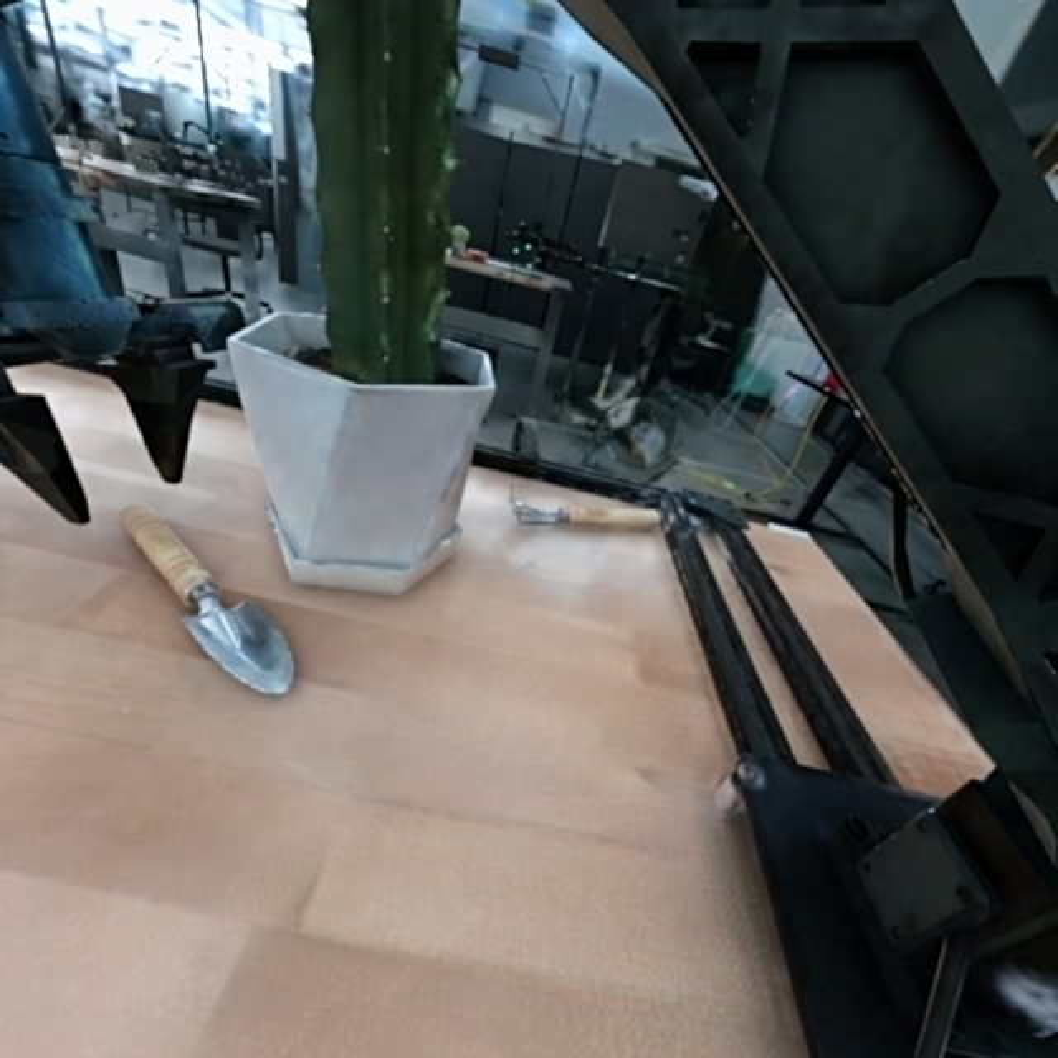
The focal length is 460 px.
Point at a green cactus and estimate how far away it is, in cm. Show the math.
Location: (376, 301)
Edges: (312, 195), (451, 187)
Span in pixels = √((451 − 312)² + (195 − 187)²) = 139 px
Actual span ≈ 6.3 cm
Depth = focal length × actual span ÷ span in pixels = 460 × 6.3 ÷ 139 = 20.8 cm
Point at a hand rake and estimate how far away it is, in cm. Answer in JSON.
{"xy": [561, 514], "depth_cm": 41.5}
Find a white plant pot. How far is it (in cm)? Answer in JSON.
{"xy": [338, 442], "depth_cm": 22.2}
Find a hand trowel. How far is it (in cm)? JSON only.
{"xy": [227, 642], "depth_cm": 23.8}
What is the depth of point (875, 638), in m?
0.381
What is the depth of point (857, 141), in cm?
8.3
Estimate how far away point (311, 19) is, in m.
0.177
